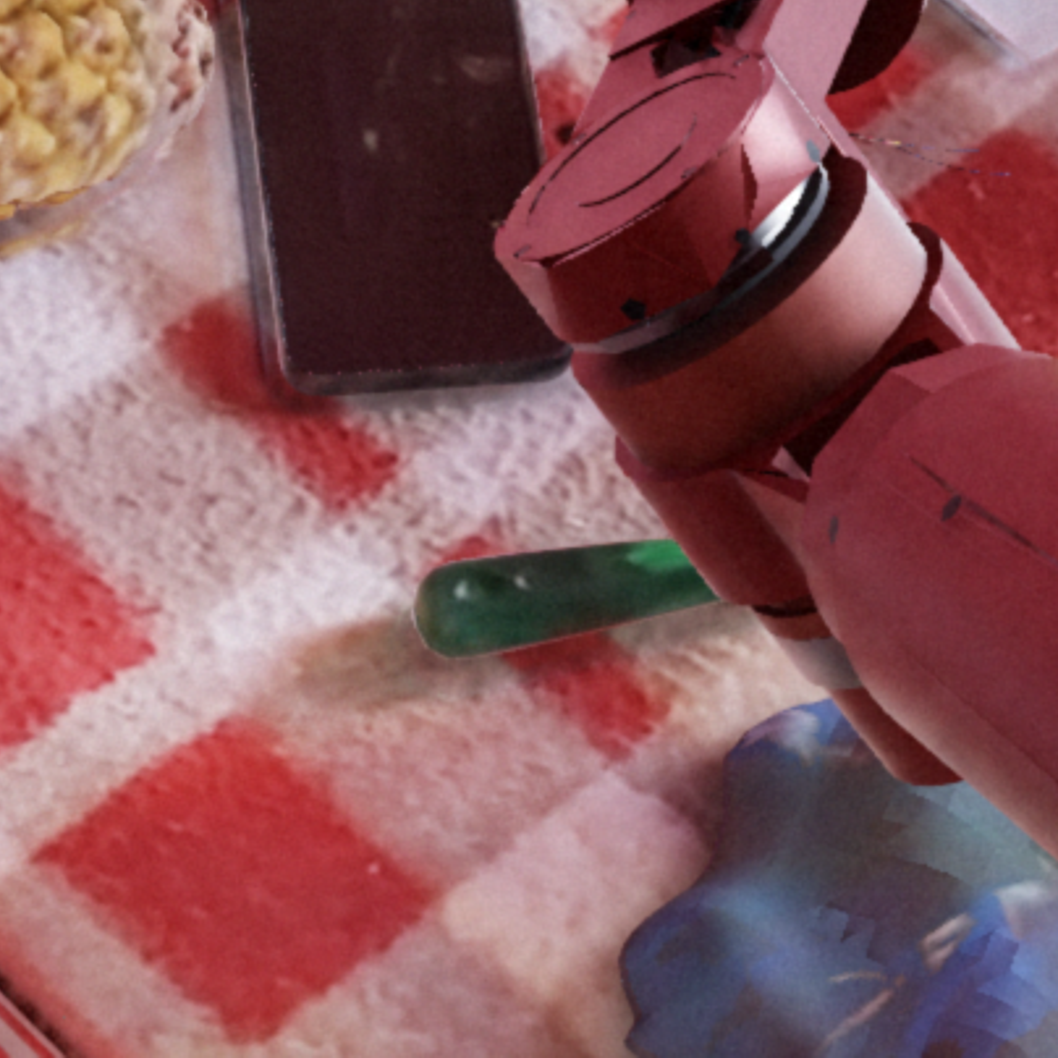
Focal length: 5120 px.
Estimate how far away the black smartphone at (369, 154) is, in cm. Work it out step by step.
Actual size: about 7.5 cm
Edge pixels: (256, 168), (541, 134)
Size in the image = sqrt((541 - 256)^2 + (168 - 134)^2) = 287 px
Distance from the camera = focal length * actual size / size in the image = 5120 * 7.5 / 287 = 133.8 cm
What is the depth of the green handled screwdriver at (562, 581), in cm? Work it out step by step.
Actual size: about 2.2 cm
Edge pixels: (556, 547), (573, 636)
Size in the image = sqrt((573 - 556)^2 + (636 - 547)^2) = 91 px
Distance from the camera = focal length * actual size / size in the image = 5120 * 2.2 / 91 = 123.8 cm
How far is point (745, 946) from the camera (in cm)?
115.7
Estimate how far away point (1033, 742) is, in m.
0.797
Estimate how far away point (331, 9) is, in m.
1.366
